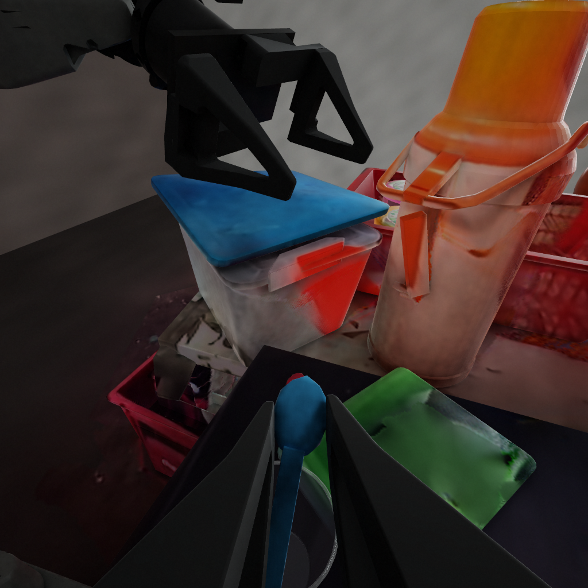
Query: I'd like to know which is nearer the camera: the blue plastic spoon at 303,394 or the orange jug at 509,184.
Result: the blue plastic spoon
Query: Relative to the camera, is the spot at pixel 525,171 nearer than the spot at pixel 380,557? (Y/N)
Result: N
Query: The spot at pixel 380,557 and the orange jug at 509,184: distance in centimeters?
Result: about 25.4 centimeters
